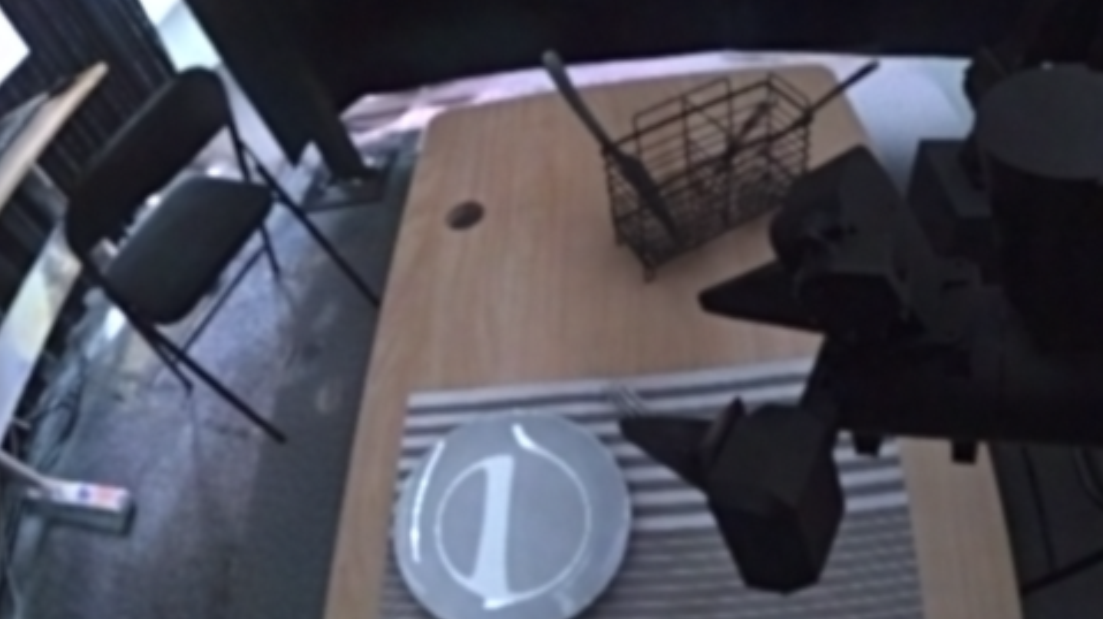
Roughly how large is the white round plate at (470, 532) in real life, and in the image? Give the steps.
True size ≈ 20.2 cm
Opposite edges: (426, 609), (596, 439)
Apparent size = √((596 - 426)² + (609 - 439)²) = 240 px
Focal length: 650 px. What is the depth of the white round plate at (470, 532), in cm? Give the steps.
Depth = focal length × true size / apparent size = 650 × 20.2 / 240 = 54.7 cm
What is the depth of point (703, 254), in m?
0.645
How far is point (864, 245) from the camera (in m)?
0.164
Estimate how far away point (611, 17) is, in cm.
150.9
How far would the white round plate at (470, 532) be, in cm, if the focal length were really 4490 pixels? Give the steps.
Depth = focal length × true size / apparent size = 4490 × 20.2 / 240 = 377.9 cm
